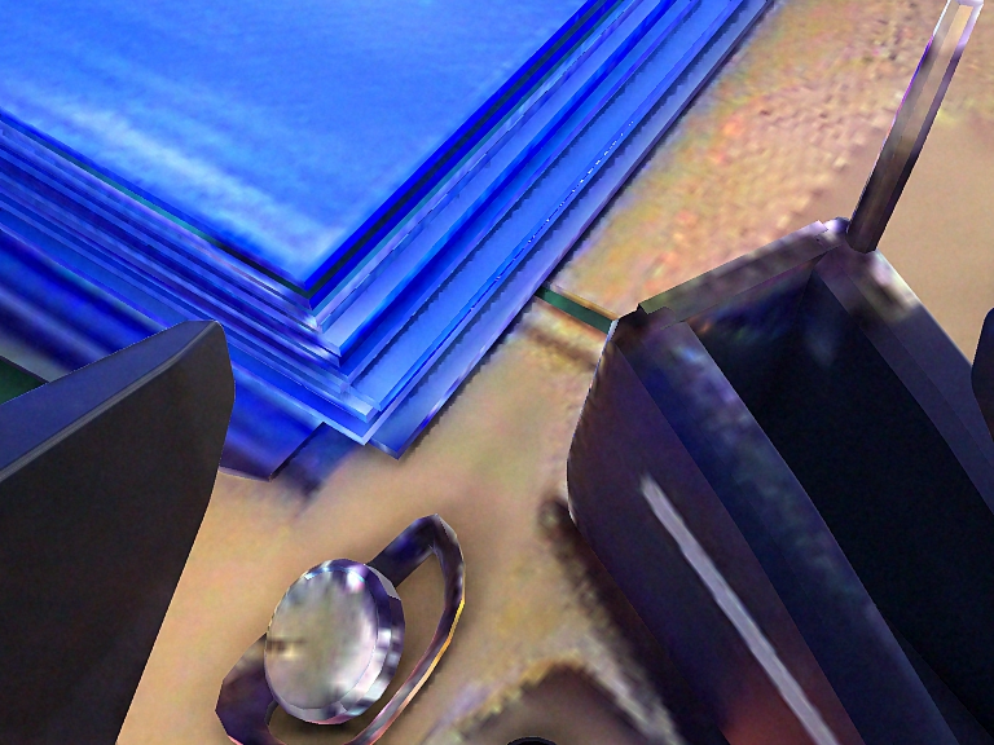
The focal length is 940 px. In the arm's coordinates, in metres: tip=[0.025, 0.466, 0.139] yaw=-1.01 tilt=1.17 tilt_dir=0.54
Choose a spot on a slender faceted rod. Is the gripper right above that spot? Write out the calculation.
Slender faceted rod: pixel (897, 151)
Where the gripper would land: (538, 742)
Gap right in the image ≈ 0.071 m
Gap up in the image ≈ 0.088 m
Image right, in the arm's axes = (cos(yaw), sin(yaw)) = (cos(-1.01), sin(-1.01)) = (0.532, -0.847)
Image up, in the arm's axes = (-sin(yaw), cos(yaw)) = (0.847, 0.532)
Move = gap right × image right + gap up × image up = 0.071 × (0.532, -0.847) + 0.088 × (0.847, 0.532) = (0.112, -0.013) m
New position = tip + move = (0.025, 0.466) + (0.112, -0.013) = (0.137, 0.453) m
Length of the move = √(0.112² + (-0.013)²) = 0.113 m
Lined up (within 0.02 m)? 0.113 ≥ 0.02, so no
